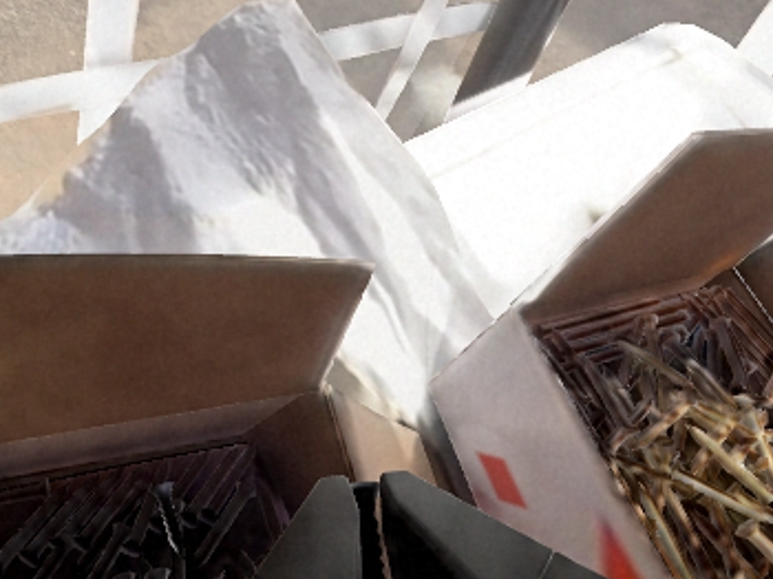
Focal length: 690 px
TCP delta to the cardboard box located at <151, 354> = 34 mm to the left; 18 mm up; 23 mm forward
